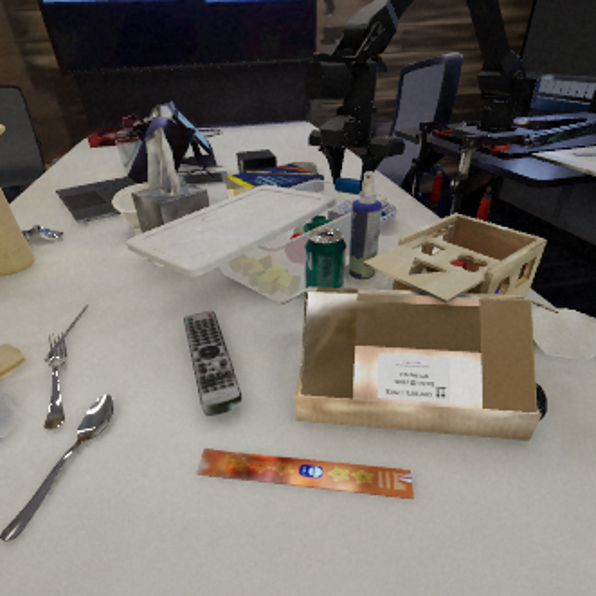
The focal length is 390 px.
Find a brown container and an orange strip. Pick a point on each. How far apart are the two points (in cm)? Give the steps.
Brown container: pixel (443, 359), depth ≈ 42.9 cm
Orange strip: pixel (337, 479), depth ≈ 39.5 cm
Difference across the image ≈ 16.8 cm
Depth difference = 42.9 − 39.5 = 3.4 cm
Straight-line distance = √(difference across the image² + depth difference²) = √(16.8² + 3.4²) = 17.1 cm
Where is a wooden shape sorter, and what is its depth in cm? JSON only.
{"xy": [514, 260], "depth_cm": 48.2}
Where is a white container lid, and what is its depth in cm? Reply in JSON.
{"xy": [166, 242], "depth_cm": 63.3}
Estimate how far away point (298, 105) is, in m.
2.179
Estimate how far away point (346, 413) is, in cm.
44.5
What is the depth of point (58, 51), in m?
1.788
